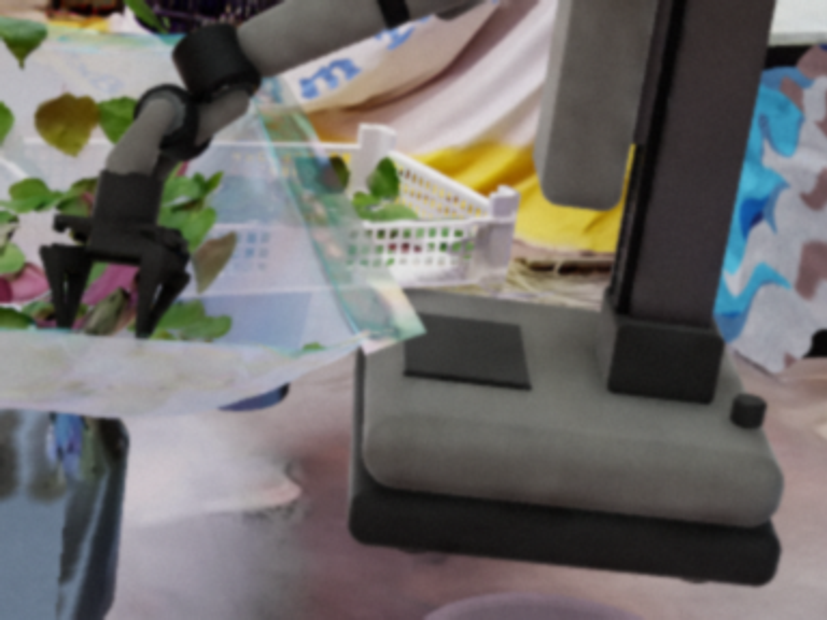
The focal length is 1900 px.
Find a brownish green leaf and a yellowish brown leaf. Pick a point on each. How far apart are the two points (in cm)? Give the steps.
Brownish green leaf: at (209, 252), depth ≈ 185.5 cm
Yellowish brown leaf: at (69, 119), depth ≈ 207.3 cm
Difference in the image plane ≈ 24.5 cm
Depth difference = 207.3 − 185.5 = 21.8 cm
Distance = √(difference in the image plane² + depth difference²) = √(24.5² + 21.8²) = 32.8 cm
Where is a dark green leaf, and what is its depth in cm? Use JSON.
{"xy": [20, 46], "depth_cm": 206.9}
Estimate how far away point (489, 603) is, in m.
1.826
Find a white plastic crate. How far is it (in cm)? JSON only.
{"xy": [487, 231], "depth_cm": 247.2}
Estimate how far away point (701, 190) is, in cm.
217.3
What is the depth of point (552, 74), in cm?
216.0
